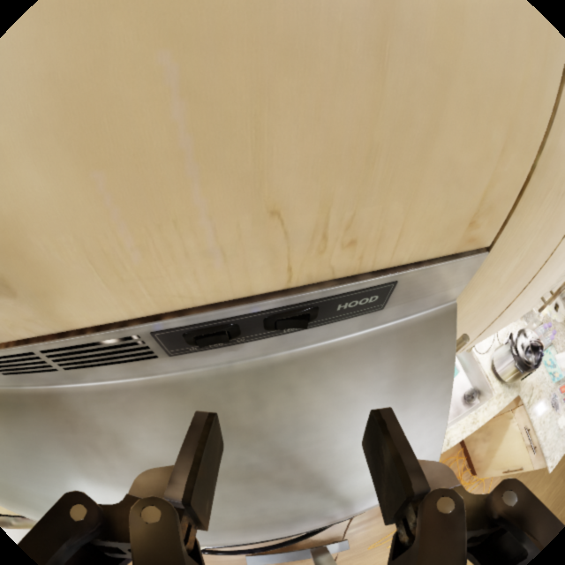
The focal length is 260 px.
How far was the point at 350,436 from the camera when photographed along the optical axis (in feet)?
0.532

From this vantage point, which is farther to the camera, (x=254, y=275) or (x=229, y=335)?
(x=229, y=335)

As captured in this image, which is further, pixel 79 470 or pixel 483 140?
pixel 79 470

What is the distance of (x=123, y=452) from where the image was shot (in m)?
0.139

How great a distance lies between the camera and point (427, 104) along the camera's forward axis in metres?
0.068

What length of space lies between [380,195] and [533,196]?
0.156m

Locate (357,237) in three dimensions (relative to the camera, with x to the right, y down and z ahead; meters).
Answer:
(0.035, -0.021, 0.115)

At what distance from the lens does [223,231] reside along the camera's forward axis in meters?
0.094

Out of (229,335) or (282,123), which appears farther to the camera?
(229,335)

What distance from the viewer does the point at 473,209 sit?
0.119 meters

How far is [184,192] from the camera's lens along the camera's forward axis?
0.253 feet

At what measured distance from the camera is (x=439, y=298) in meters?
0.188

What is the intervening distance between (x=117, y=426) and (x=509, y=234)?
34.5cm

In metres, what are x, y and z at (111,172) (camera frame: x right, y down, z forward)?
(-0.053, -0.034, 0.063)

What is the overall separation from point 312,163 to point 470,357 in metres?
1.514

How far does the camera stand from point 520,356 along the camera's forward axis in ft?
2.686

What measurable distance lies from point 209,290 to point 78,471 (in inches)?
8.19
